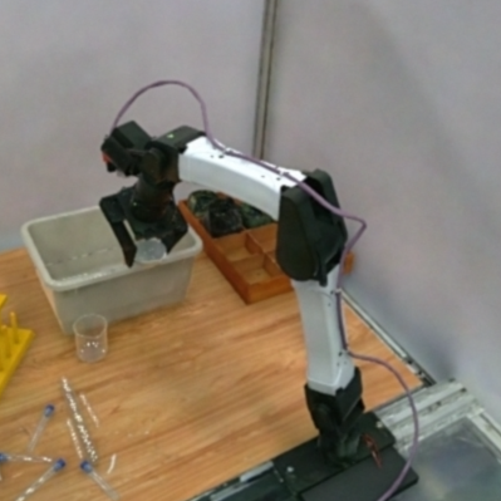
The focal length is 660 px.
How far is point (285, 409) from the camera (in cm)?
113.1
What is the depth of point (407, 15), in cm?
116.3
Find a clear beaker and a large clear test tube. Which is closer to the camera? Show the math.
Clear beaker: pixel (89, 344), depth ≈ 113.9 cm
Large clear test tube: pixel (91, 452), depth ≈ 99.8 cm
Compare the depths: 99.8 < 113.9
Closer to the camera: large clear test tube
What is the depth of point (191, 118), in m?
1.536
